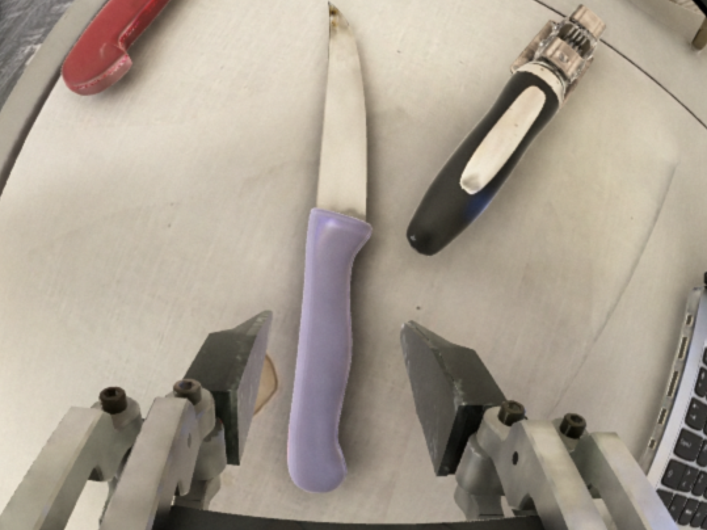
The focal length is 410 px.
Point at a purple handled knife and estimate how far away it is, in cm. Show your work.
Position in the image: (308, 434)
Endpoints: (305, 245), (358, 250)
Size in the image = √((358 - 305)² + (250 - 245)²) = 53 px
Actual size ≈ 2.1 cm
Depth = focal length × actual size / size in the image = 410 × 2.1 / 53 = 16.2 cm
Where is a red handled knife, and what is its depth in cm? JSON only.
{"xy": [112, 34], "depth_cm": 15.5}
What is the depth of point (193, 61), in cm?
17.4
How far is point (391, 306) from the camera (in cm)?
17.1
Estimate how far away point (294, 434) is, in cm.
15.4
